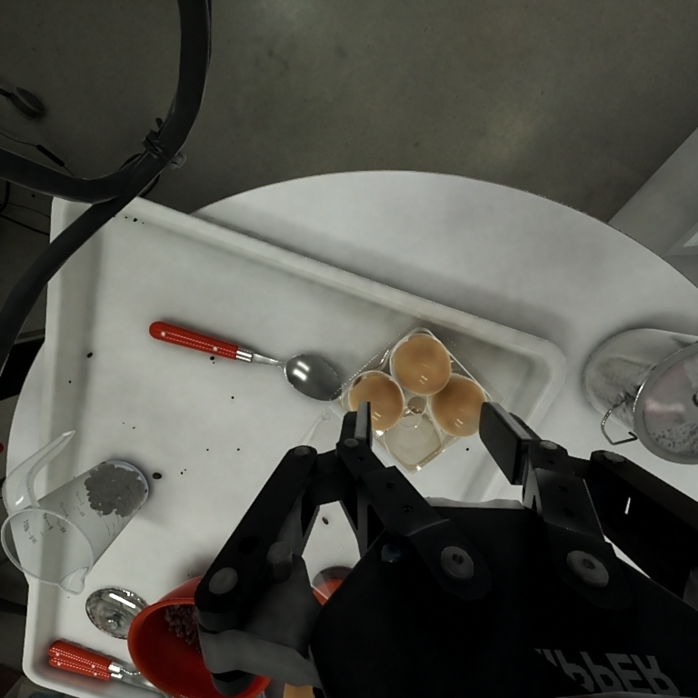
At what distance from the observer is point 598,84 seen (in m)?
0.81

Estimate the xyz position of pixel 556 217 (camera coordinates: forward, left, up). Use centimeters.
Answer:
(25.1, -17.4, 11.0)

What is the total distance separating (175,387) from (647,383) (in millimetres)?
403

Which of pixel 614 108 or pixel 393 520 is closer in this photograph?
pixel 393 520

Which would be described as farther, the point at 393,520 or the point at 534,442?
the point at 534,442

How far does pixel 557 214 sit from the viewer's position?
0.823 feet

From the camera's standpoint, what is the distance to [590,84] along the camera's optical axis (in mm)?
810

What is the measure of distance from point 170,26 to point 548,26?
3.356 feet

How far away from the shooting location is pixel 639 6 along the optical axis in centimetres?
76.4

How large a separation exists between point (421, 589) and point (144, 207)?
0.986ft

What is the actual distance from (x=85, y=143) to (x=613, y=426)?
56.25 inches

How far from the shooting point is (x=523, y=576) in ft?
0.22

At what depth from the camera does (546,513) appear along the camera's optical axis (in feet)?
0.25

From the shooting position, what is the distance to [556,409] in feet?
0.96

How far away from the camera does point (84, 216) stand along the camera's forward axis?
0.09 m

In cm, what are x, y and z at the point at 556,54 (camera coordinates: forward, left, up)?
(79.8, -55.4, 78.6)
